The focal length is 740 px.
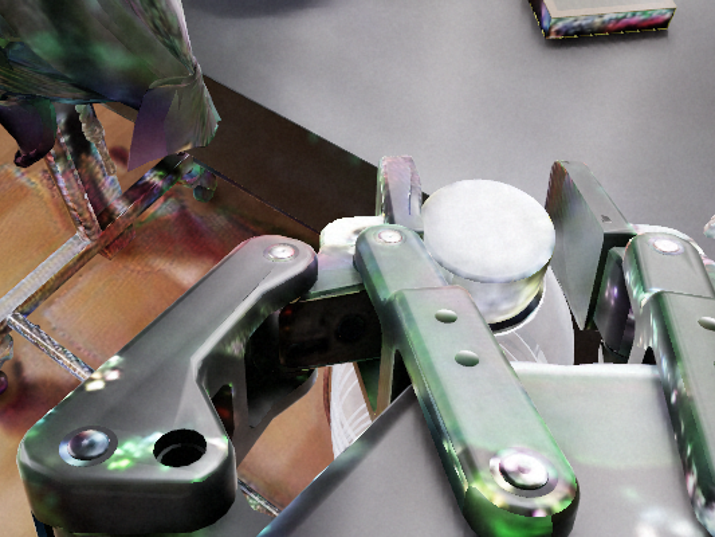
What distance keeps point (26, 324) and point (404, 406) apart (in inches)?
29.87

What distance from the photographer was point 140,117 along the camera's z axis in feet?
1.34

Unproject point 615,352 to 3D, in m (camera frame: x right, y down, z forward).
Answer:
(0.047, 0.015, 0.136)

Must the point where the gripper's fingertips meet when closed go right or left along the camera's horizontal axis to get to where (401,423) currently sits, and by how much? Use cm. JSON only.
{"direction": "left", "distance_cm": 2.3}

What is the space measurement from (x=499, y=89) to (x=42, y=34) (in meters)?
0.30

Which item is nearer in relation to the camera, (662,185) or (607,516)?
(607,516)

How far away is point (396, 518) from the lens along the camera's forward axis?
7.9 centimetres

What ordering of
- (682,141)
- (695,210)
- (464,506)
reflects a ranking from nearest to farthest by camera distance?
1. (464,506)
2. (695,210)
3. (682,141)

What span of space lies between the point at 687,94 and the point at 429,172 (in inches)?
7.60

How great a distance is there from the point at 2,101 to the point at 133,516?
1.362ft

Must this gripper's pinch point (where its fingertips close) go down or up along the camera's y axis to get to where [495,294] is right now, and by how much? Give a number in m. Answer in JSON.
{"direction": "down", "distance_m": 0.022}

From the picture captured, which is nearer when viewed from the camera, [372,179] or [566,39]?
[372,179]

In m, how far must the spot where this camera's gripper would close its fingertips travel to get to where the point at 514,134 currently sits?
0.32

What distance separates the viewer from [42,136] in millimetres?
438

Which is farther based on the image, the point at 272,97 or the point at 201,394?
the point at 272,97

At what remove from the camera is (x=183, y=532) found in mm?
82

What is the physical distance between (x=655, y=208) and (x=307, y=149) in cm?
22.1

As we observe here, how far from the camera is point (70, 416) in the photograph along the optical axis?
0.283 feet

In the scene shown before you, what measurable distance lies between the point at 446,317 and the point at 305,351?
0.111 feet

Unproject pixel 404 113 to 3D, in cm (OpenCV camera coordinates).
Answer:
(3.1, -10.2, 48.7)

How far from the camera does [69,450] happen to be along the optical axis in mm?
82

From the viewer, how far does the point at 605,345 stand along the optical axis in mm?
138

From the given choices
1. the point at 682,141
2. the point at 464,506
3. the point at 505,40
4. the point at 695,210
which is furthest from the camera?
the point at 505,40

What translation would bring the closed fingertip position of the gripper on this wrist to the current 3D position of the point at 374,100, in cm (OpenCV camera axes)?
(-1.7, -9.6, 32.2)

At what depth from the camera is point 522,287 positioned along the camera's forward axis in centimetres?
15.2

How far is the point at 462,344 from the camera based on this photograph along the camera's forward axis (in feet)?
0.31

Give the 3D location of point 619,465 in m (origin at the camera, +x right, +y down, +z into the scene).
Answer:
(0.030, 0.023, 0.086)
